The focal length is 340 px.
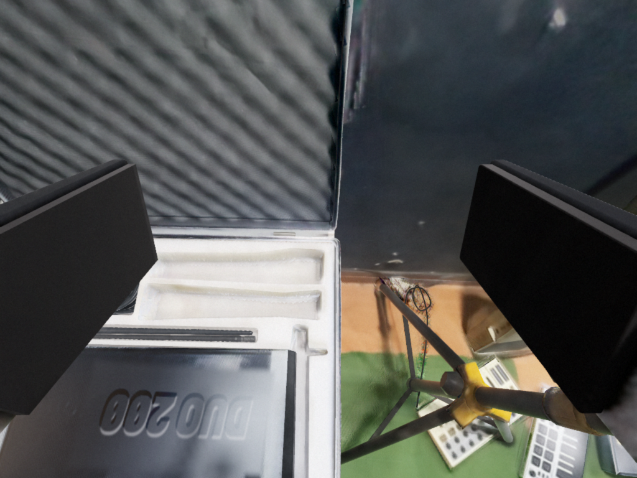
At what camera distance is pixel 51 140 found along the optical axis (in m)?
0.45

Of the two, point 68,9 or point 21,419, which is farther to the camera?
point 21,419

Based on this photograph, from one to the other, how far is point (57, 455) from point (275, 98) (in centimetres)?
53.6

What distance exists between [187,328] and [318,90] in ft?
1.26

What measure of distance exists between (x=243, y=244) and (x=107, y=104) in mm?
260

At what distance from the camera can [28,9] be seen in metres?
0.34

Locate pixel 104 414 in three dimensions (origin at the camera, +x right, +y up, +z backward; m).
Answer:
(-0.292, -0.239, -0.464)

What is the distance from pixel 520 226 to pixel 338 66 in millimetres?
359

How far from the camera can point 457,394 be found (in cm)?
71.1

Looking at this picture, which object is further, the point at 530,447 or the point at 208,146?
the point at 530,447

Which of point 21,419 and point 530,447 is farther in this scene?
point 530,447

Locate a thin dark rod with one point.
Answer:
(245,339)

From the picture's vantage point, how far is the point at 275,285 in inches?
20.87

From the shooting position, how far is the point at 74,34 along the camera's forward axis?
355 mm

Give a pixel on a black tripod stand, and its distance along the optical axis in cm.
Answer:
(506, 402), 57.4 cm

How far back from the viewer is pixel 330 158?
1.526 feet

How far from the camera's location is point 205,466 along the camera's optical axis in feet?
1.45

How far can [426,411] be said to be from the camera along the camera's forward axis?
1211mm

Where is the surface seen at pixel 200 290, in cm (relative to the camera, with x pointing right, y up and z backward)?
(-19.1, -8.4, -55.1)
